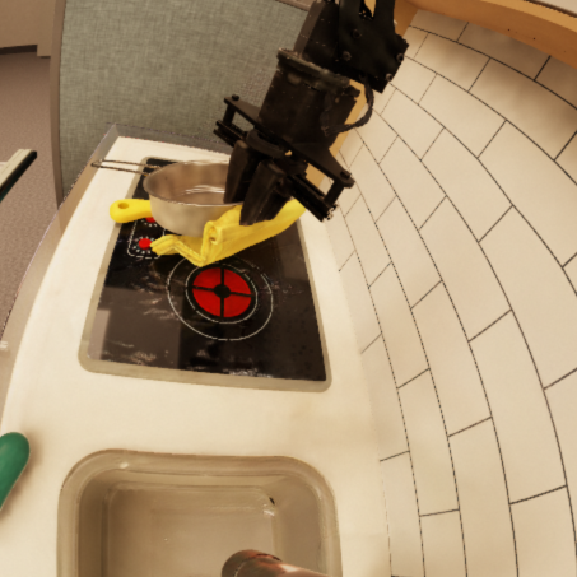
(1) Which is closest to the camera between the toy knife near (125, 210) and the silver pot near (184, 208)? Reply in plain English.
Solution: The silver pot, I think.
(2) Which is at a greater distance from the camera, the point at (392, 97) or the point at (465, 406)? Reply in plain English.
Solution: It would be the point at (392, 97).
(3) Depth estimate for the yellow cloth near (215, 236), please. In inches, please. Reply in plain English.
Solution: About 7.9 in.
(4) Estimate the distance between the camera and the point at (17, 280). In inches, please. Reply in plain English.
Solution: I'd say 30.3 in.
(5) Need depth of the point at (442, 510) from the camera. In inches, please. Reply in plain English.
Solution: 6.1 in.
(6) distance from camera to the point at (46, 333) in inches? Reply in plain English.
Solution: The depth is 7.0 in.
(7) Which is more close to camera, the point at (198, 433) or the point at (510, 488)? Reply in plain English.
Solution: Should be the point at (510, 488).
